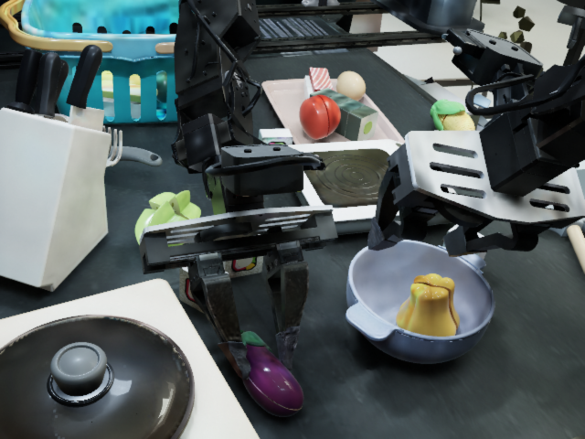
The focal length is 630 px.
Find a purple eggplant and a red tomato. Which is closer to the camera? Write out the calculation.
Purple eggplant: at (279, 390), depth ≈ 45.1 cm
Red tomato: at (334, 118), depth ≈ 79.7 cm
Depths: 45.1 < 79.7
Closer: purple eggplant
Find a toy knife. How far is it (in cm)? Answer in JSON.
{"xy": [85, 62], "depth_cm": 51.5}
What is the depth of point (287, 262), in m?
0.48
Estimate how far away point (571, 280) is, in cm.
64.1
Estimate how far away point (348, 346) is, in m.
0.54
